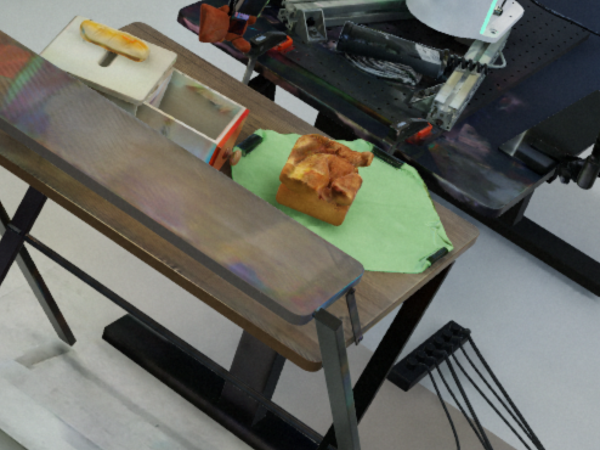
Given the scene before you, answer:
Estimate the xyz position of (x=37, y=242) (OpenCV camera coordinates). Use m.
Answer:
(-0.399, 0.027, 2.540)

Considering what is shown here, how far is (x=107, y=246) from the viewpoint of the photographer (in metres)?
3.28

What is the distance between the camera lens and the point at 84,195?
2.15m

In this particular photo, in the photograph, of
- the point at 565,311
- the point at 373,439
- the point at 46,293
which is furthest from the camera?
the point at 565,311

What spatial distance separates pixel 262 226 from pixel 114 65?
36.8cm

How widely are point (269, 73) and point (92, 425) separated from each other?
2.374 ft

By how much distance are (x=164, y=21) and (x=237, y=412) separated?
142.5 cm

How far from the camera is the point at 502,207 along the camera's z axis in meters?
2.41

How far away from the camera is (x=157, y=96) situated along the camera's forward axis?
2247 mm

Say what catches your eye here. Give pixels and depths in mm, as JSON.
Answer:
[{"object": "yellow bread roll", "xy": [122, 48], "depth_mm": 2227}, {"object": "orange plush toy", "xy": [220, 23], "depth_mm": 2195}, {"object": "black cylinder", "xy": [356, 37], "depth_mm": 2579}]

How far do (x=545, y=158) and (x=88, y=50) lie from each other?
2.431 feet

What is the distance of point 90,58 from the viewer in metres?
2.20

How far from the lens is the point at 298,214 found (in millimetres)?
2250

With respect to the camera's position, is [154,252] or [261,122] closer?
[154,252]

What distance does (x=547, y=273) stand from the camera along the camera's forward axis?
367.4 cm

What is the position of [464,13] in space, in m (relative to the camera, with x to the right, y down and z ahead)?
(0.260, -0.332, 2.648)

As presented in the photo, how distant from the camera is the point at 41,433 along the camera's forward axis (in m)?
2.81
